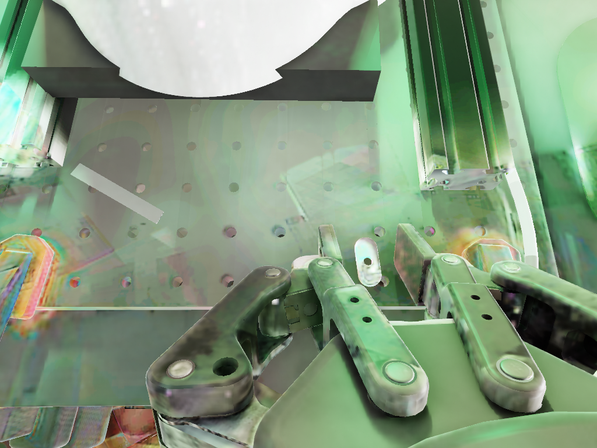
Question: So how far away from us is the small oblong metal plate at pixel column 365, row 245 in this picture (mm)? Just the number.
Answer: 186

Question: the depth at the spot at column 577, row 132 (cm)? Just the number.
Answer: 22.1

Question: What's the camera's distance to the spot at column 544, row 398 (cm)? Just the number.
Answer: 7.9

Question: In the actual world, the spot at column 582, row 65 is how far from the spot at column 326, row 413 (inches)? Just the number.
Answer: 10.7

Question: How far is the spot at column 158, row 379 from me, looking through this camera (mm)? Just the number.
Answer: 82

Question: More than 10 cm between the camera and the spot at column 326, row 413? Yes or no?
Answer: No.

